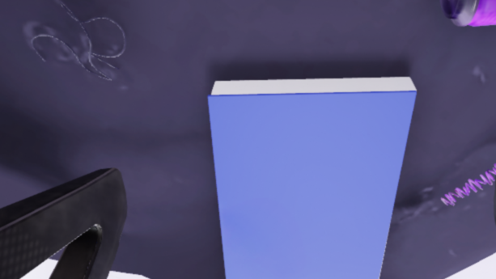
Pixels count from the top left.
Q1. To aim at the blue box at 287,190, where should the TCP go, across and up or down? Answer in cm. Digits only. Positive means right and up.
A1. -0.6, -2.6

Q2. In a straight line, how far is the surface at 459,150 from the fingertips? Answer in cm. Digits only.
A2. 6.9

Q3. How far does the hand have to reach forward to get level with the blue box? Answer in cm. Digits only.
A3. 3.0

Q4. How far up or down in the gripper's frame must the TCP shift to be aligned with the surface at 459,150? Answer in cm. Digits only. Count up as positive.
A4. -1.6

